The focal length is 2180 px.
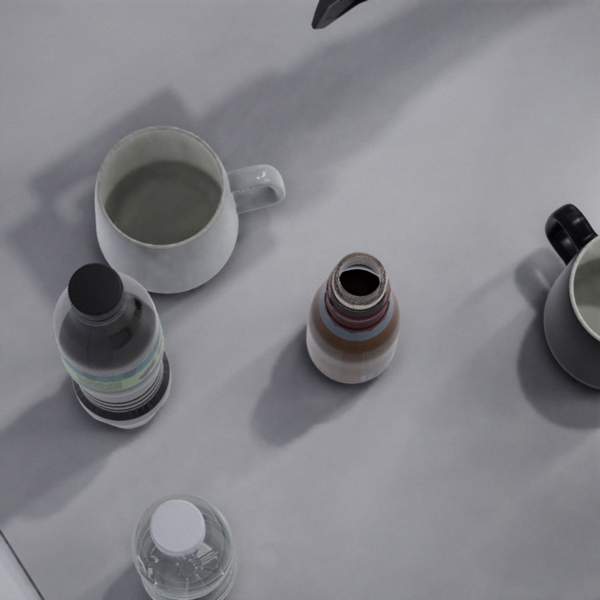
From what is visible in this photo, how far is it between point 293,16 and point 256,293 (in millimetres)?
199

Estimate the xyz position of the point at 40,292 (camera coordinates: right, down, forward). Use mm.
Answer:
(-172, -5, 1445)

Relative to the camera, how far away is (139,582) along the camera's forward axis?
1.40 metres

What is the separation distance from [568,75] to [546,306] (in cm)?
17.2

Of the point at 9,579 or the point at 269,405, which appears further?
the point at 269,405

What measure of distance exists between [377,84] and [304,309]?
0.546 ft

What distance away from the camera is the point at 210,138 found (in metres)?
1.47

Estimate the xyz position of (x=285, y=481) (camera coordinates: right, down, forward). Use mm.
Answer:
(-9, 118, 1414)

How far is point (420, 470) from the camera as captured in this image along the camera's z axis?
1417 millimetres

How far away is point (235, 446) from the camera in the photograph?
1.42m

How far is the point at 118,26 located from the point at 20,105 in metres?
0.09

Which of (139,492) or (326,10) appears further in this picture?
(139,492)

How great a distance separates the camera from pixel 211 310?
1.44 metres

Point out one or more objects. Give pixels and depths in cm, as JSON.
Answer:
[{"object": "white mug", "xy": [154, 198], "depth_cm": 145.7}, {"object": "clear water bottle", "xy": [183, 536], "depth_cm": 122.7}, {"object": "brown drink bottle", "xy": [340, 306], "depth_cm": 129.7}]

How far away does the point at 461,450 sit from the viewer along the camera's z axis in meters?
1.42

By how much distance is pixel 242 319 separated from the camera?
1.44 meters

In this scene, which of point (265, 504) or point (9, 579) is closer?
point (9, 579)

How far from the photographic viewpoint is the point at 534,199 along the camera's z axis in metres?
1.47
